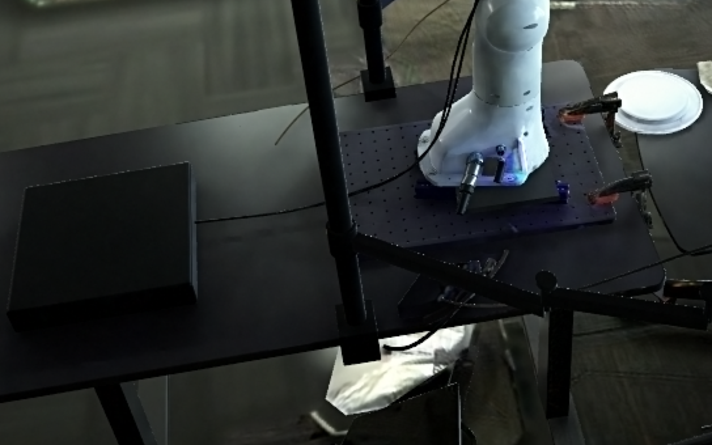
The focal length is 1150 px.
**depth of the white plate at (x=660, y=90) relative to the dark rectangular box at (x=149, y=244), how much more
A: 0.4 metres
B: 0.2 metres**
A

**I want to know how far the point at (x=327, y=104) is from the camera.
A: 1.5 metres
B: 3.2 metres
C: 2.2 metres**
A

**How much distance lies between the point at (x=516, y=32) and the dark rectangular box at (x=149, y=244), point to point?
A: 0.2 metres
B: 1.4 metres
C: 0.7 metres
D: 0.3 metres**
C

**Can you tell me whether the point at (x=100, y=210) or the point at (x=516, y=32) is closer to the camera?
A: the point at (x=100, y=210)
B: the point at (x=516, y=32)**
B

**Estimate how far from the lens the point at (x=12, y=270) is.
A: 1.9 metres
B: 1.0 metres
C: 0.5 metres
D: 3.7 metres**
A

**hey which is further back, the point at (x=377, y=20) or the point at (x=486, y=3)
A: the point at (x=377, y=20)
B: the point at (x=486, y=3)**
A

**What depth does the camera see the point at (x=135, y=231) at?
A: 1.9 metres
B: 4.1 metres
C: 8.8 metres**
A

